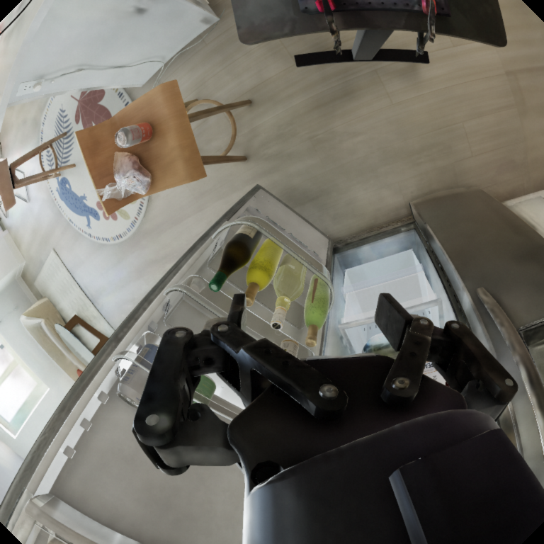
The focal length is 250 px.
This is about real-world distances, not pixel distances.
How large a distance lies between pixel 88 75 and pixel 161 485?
1.439m

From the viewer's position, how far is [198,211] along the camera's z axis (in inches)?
59.63

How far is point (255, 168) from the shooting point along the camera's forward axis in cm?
127.6

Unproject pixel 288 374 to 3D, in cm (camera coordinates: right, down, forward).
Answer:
(0.5, 3.2, 7.6)

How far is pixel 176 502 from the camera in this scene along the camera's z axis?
1.028 ft

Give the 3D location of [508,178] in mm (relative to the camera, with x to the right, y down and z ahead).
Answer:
(1272, -504, 876)

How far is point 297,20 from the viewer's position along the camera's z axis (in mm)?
334

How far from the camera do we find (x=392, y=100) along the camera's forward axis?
89.7 cm

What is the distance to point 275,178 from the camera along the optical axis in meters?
1.283

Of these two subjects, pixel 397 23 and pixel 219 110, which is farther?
pixel 219 110

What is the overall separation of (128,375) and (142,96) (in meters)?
0.795

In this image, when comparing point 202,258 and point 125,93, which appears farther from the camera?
point 125,93

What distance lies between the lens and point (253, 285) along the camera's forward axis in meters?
0.589

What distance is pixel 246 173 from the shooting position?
1.303m

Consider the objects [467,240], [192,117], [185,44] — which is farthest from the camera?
[185,44]

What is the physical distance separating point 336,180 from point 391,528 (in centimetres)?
132.4

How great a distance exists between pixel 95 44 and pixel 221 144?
33.07 inches
